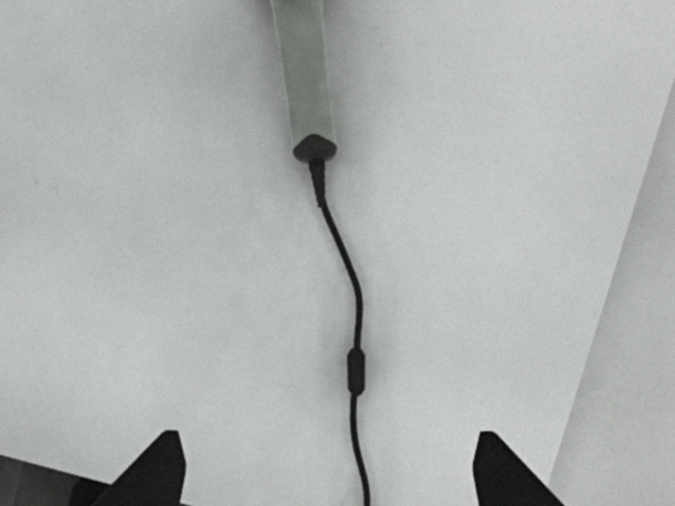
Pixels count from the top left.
Point (177, 17) and the black cable at (355, 355): distance?
271 millimetres
Point (302, 251) and point (287, 78): distance?
122 millimetres
Point (288, 340) and point (558, 39): distance?
295 millimetres
Point (55, 128) and point (151, 82): distance?
78 millimetres
Does point (287, 78) lie farther from the camera than point (177, 17)?
Nope
